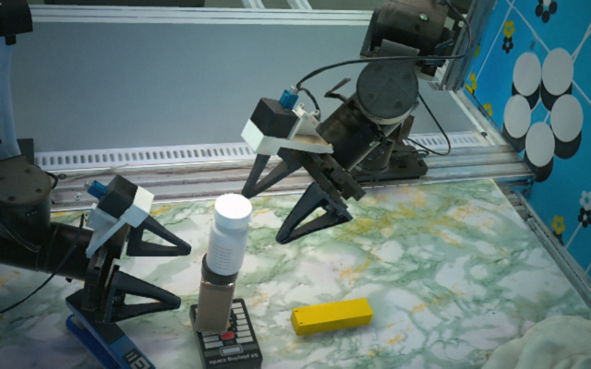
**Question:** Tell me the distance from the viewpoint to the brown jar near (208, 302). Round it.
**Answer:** 80 centimeters

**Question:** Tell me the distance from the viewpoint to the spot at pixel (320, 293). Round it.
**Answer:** 95 centimeters

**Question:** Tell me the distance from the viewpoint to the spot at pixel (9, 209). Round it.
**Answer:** 68 centimeters

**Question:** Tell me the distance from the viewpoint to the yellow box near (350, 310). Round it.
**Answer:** 90 centimeters

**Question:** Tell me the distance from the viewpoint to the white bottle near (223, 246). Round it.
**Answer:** 74 centimeters

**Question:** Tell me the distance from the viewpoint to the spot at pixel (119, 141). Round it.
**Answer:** 111 centimeters

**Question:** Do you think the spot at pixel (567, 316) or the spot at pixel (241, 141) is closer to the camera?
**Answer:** the spot at pixel (567, 316)

